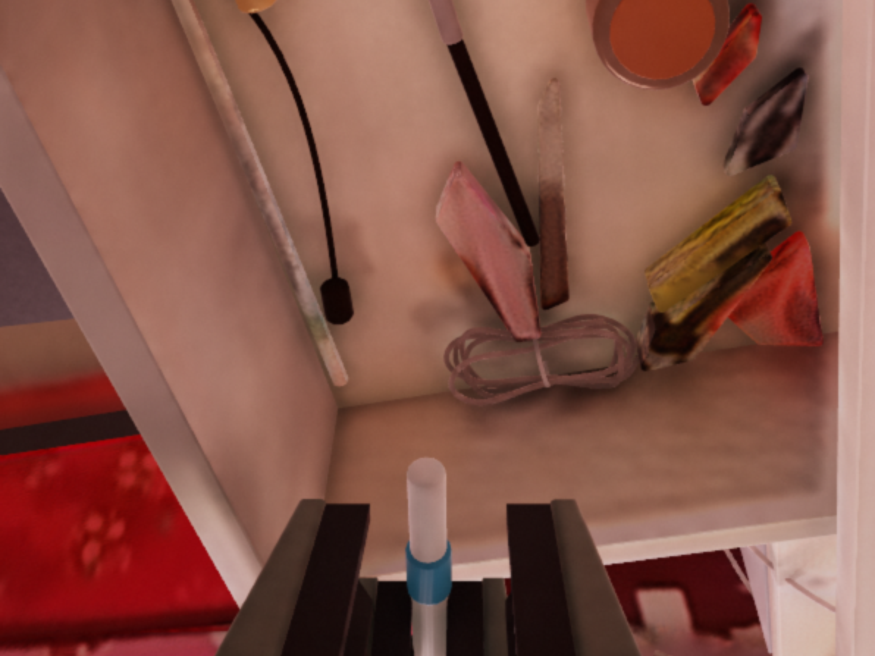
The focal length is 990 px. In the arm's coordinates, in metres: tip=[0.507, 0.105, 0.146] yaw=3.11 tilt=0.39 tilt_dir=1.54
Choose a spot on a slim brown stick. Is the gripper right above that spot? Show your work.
Slim brown stick: pixel (560, 294)
Going straight down, the gripper lands at: (453, 55)
Error right in the image ≈ 0.041 m
Error up in the image ≈ -0.105 m
Image right, in the arm's axes = (cos(yaw), sin(yaw)) = (cos(3.11), sin(3.11)) = (-1.000, 0.032)
Image up, in the arm's axes = (-sin(yaw), cos(yaw)) = (-0.032, -1.000)
Move = error right · image right + error up · image up = 0.041 · (-1.000, 0.032) + (-0.105) · (-0.032, -1.000) = (-0.038, 0.106) m
New position = tip + move = (0.507, 0.105) + (-0.038, 0.106) = (0.469, 0.211) m
Distance to move = √((-0.038)² + 0.106²) = 0.113 m
Lined up (within 0.02 m)? 0.113 ≥ 0.02, so no
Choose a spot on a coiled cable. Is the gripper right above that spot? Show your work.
Coiled cable: pixel (624, 369)
Going straight down, the gripper lands at: (453, 55)
Error right in the image ≈ 0.069 m
Error up in the image ≈ -0.139 m
Image right, in the arm's axes = (cos(yaw), sin(yaw)) = (cos(3.11), sin(3.11)) = (-1.000, 0.032)
Image up, in the arm's axes = (-sin(yaw), cos(yaw)) = (-0.032, -1.000)
Move = error right · image right + error up · image up = 0.069 · (-1.000, 0.032) + (-0.139) · (-0.032, -1.000) = (-0.065, 0.141) m
New position = tip + move = (0.507, 0.105) + (-0.065, 0.141) = (0.442, 0.246) m
Distance to move = √((-0.065)² + 0.141²) = 0.155 m
Lined up (within 0.02 m)? 0.155 ≥ 0.02, so no
